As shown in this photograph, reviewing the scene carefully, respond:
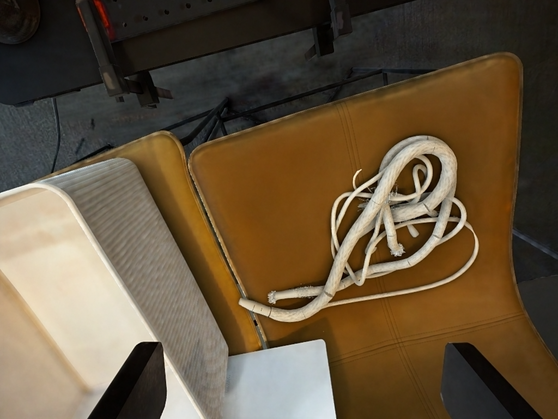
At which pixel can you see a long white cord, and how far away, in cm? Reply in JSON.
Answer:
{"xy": [462, 222], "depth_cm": 45.9}

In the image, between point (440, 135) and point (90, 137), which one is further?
point (90, 137)

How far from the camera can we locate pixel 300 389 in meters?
0.446

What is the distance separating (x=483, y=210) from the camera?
1.546ft

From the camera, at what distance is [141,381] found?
3.05 inches

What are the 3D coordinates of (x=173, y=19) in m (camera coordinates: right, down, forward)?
(-0.121, -0.217, 0.353)

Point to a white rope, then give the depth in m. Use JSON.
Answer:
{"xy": [393, 265], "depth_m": 0.492}

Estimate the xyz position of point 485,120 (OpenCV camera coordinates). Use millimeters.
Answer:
(279, -121, 418)

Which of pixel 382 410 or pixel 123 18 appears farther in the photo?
pixel 382 410

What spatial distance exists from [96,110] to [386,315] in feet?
3.632

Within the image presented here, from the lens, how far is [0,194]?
25.6cm

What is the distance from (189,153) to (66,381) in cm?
79.1

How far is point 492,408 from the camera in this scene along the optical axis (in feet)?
0.237

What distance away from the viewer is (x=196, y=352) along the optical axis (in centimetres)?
39.5

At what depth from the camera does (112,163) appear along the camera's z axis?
365mm

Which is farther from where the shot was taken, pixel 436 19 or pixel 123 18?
pixel 436 19

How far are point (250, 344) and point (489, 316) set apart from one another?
1.289 feet

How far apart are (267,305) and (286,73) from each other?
844 mm

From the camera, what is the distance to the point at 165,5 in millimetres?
348
